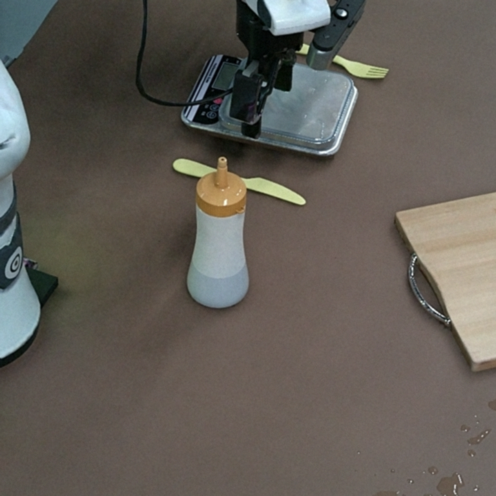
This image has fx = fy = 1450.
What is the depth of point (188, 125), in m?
1.811
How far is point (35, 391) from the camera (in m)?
1.530
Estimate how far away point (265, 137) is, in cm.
180.0
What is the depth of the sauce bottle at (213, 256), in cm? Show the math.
Actual span ≈ 5.9 cm
Edge pixels: (193, 254), (245, 260)
Span in the image = √((245 − 193)² + (260 − 254)²) = 52 px
Depth = focal length × actual span ÷ span in the image = 1450 × 5.9 ÷ 52 = 164.5 cm
